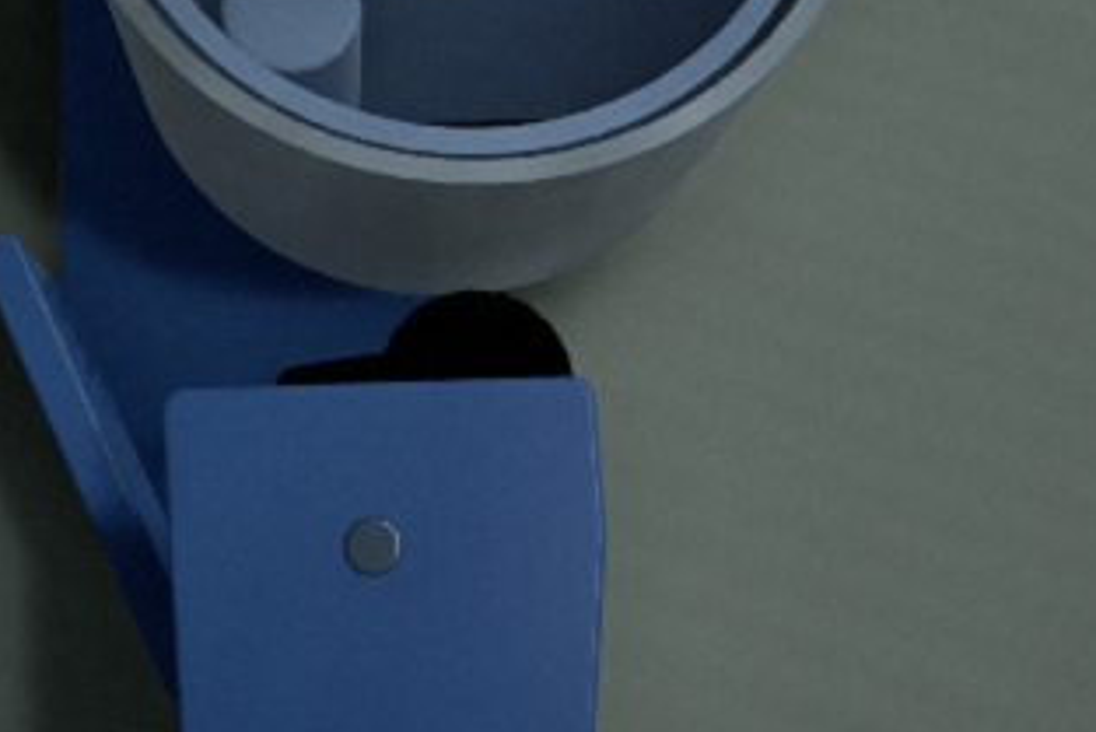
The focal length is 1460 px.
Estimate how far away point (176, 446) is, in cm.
12.5
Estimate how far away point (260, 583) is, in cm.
12.2
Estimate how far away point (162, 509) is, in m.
0.172
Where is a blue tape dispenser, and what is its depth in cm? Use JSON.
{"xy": [390, 499], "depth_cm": 12.4}
